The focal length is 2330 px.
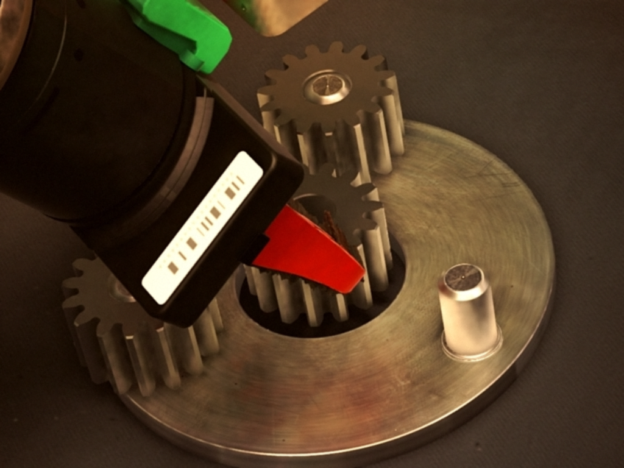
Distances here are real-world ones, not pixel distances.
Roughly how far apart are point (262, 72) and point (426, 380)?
6.14 inches

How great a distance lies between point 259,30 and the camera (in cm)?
58.9

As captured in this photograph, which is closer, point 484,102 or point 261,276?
point 261,276

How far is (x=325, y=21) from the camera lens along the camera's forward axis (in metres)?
0.78

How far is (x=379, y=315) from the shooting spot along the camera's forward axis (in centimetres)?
66.7

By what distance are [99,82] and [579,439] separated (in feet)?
0.57

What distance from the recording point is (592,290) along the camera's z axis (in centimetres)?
67.3

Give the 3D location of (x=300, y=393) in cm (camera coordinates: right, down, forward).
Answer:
(-0.3, 4.5, 65.1)

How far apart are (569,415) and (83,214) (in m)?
0.15

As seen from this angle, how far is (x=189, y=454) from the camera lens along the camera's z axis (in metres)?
0.65

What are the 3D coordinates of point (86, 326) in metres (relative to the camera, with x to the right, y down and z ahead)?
(-0.063, 0.026, 0.648)

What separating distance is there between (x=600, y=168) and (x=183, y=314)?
0.18 meters

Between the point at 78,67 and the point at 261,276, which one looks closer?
the point at 78,67

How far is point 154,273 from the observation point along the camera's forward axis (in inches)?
22.66

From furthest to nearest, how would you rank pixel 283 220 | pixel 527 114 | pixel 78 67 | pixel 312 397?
pixel 527 114 → pixel 312 397 → pixel 283 220 → pixel 78 67

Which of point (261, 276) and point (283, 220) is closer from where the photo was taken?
point (283, 220)

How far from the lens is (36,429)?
66.6cm

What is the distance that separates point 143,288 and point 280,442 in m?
0.08

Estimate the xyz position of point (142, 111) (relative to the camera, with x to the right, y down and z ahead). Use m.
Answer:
(-0.041, -0.030, 0.568)

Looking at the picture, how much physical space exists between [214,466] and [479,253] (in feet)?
0.33

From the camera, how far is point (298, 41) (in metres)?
0.77

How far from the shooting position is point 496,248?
67.9 cm

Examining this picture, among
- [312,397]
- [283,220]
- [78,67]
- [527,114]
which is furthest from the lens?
[527,114]
